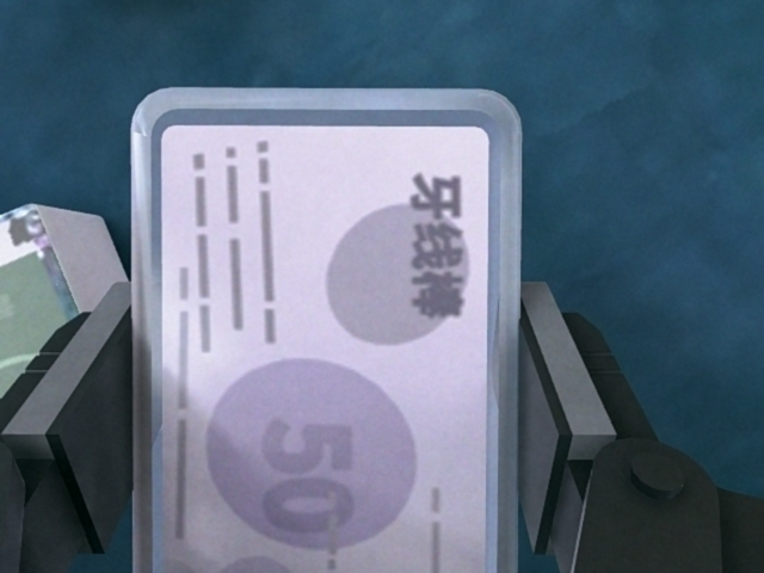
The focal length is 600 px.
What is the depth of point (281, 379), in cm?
8.8
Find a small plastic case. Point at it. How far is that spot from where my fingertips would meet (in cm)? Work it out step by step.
Where the fingertips would meet: pixel (333, 334), depth: about 10.3 cm
Small plastic case: pixel (395, 322), depth: about 8.7 cm
Forward = object depth - fingertip depth = 8.7 - 10.3 = -1.6 cm
Right of the fingertips: about 1.0 cm
Down from the fingertips: about -0.3 cm
Distance = sqrt(forward^2 + right^2 + down^2) = sqrt((-1.6)^2 + 1.0^2 + (-0.3)^2) = 1.9 cm
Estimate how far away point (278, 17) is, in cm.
20.6
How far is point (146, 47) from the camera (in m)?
0.207
